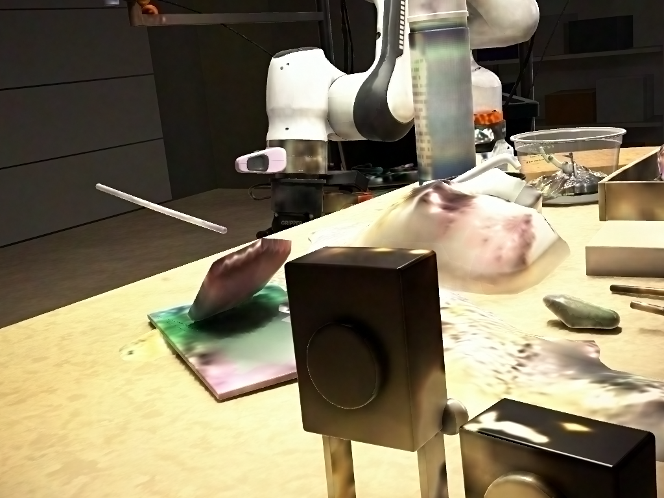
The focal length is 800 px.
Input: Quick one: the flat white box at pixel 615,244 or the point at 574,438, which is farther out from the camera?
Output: the flat white box at pixel 615,244
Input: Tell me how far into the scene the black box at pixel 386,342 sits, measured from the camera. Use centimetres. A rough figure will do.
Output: 23 cm
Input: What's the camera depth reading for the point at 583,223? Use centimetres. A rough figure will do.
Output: 74 cm
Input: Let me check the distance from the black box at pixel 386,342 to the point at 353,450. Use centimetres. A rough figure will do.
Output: 14 cm
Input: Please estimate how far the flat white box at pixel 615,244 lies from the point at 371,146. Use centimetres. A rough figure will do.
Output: 128 cm
